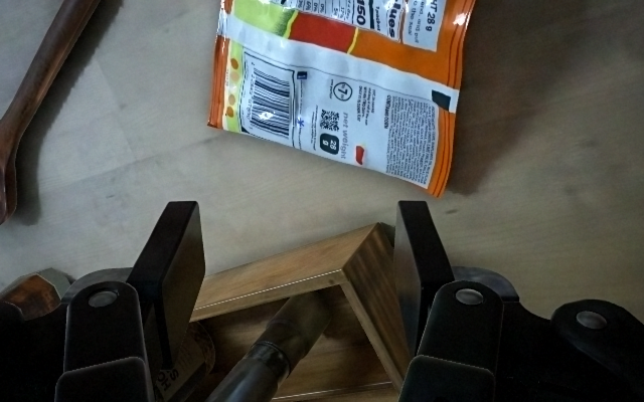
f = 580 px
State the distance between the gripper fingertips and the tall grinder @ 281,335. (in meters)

0.171 m

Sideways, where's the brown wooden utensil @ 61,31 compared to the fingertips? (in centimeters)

left by 14.5 cm

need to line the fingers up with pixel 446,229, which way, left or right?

right

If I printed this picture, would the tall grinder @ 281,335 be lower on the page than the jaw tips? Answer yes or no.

yes

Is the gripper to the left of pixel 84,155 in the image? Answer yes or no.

no

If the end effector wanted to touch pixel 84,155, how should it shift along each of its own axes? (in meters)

left by 0.153 m, down by 0.075 m and forward by 0.233 m

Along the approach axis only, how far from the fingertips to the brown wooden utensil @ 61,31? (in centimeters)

21.7 cm

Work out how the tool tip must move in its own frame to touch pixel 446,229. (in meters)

right by 0.070 m, down by 0.075 m and forward by 0.133 m

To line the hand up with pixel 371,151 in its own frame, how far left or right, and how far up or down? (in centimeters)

right by 3.0 cm and down by 3.2 cm

